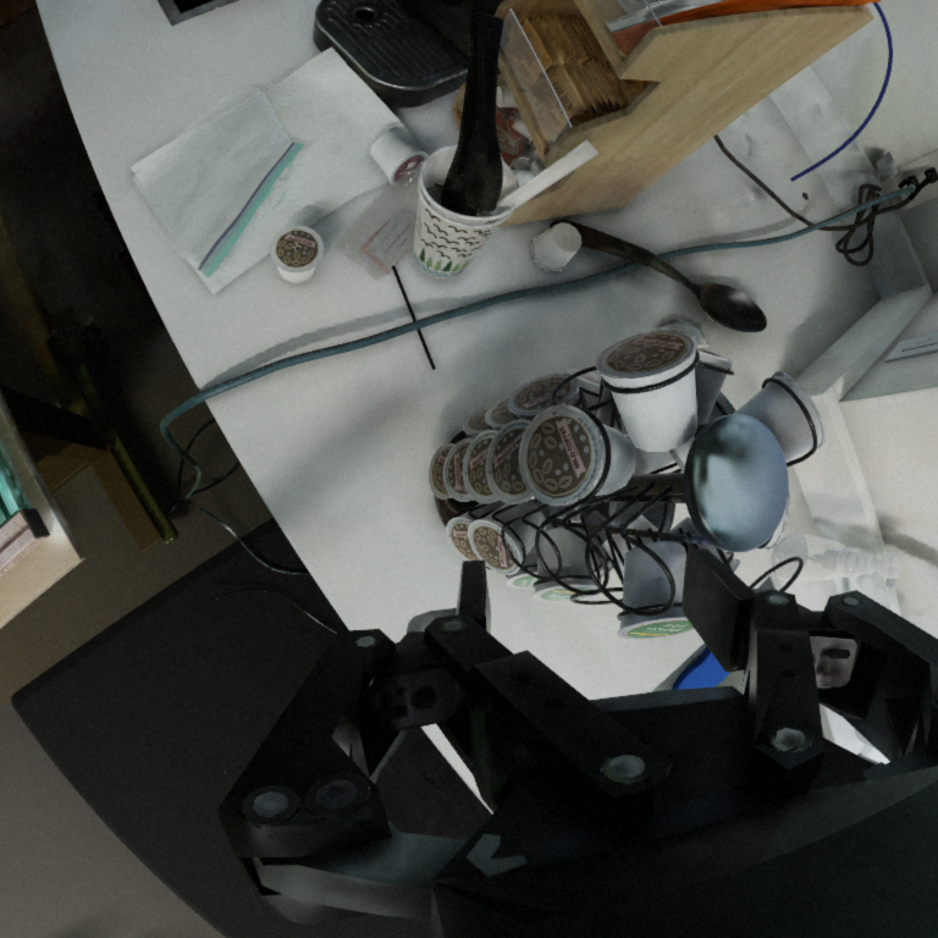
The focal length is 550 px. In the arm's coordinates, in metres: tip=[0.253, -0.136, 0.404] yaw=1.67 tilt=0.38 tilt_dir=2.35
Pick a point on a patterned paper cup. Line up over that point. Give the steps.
Patterned paper cup: pixel (440, 241)
Going straight down, the gripper lands at: (395, 517)
Error right in the picture ≈ 0.033 m
Error up in the picture ≈ 0.247 m
Picture right, in the arm's axes = (cos(yaw), sin(yaw)) = (cos(1.67), sin(1.67)) = (-0.099, 0.995)
Picture up, in the arm's axes = (-sin(yaw), cos(yaw)) = (-0.995, -0.099)
Move = error right · picture right + error up · picture up = 0.033 · (-0.099, 0.995) + 0.247 · (-0.995, -0.099) = (-0.249, 0.008) m
Goal = tip + move = (0.253, -0.136) + (-0.249, 0.008) = (0.004, -0.128) m
Length of the move = √((-0.249)² + 0.008²) = 0.249 m
Lined up before the move (within 0.02 m)? 0.249 ≥ 0.02, so no
